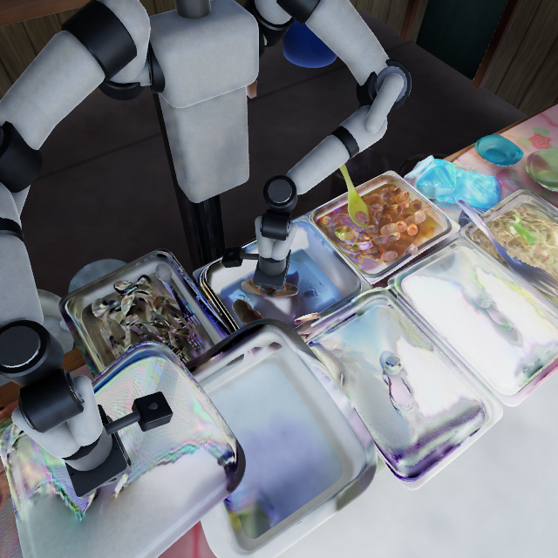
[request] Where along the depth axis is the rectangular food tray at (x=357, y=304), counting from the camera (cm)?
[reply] 94.4
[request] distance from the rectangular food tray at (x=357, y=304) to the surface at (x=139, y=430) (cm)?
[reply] 51.2
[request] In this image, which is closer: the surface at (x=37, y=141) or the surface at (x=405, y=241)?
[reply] surface at (x=37, y=141)
